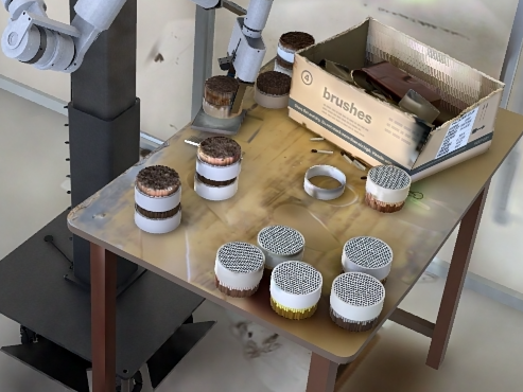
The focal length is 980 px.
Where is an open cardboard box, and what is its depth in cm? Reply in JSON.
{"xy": [335, 114], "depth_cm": 230.1}
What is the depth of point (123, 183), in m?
2.172
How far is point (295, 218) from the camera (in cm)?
210.3
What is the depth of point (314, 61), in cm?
241.2
